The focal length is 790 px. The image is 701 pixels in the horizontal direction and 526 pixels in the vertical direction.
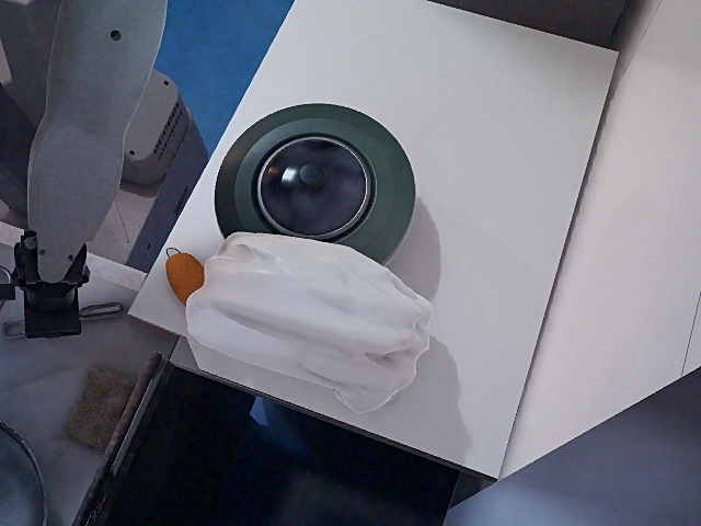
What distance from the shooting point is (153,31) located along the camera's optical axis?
0.82m

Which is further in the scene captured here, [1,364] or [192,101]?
[192,101]

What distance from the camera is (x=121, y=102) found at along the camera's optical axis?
0.83 meters

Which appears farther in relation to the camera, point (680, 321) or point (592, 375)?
point (592, 375)

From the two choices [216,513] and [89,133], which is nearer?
[89,133]

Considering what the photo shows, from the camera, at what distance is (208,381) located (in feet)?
4.37

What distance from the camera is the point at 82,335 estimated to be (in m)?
1.11

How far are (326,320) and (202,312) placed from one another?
154mm

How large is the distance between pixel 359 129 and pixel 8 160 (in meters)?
0.81

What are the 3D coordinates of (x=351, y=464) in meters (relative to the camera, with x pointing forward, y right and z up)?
(1.814, 0.001, -0.461)

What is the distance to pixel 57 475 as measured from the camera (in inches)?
41.06

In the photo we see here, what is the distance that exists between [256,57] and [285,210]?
4.259 feet

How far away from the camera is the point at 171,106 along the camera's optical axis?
5.697 feet

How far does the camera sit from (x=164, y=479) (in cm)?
126.8

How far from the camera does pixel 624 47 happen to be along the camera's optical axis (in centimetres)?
125.4

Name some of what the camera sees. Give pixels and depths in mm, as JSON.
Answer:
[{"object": "brown sponge", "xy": [108, 402], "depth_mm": 1054}, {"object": "white plastic bag", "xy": [379, 319], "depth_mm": 891}, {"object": "bent metal utensil", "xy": [87, 312], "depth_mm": 1111}]

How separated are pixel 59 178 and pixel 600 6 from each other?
91.2cm

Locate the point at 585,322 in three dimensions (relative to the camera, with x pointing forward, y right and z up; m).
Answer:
(0.750, 0.223, -0.057)
